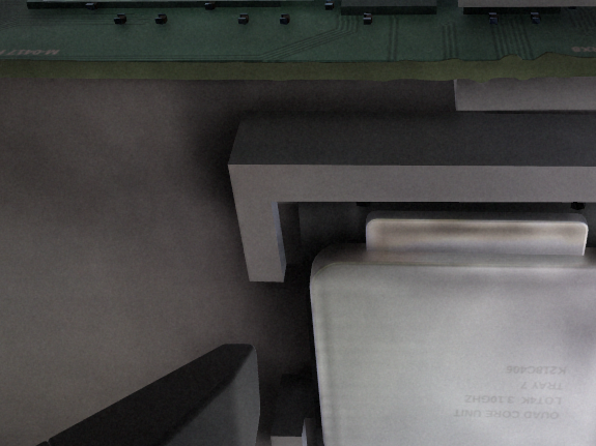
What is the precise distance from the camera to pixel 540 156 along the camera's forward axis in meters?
0.098

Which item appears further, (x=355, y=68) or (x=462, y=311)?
(x=462, y=311)

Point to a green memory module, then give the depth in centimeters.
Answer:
[44,8], 9.0 centimeters

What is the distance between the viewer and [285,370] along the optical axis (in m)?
0.139

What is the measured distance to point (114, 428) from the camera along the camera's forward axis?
0.257 feet

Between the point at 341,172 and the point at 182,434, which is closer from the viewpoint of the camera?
the point at 182,434

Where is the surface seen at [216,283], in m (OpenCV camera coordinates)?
(-0.012, 0.009, 0.130)

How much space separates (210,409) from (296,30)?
39 millimetres

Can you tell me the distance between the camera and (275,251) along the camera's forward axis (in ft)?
0.355

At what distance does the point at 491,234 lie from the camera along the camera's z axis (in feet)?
0.334

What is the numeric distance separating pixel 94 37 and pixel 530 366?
0.069 m

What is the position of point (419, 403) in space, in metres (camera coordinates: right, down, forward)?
(0.017, 0.026, 0.117)

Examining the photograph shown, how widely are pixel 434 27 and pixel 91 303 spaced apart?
0.079 metres

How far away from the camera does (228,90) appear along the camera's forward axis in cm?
11.1

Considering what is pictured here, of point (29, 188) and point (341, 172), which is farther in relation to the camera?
point (29, 188)

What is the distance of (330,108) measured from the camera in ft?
0.362

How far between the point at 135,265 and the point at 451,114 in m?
0.054

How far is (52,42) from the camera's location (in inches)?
3.21
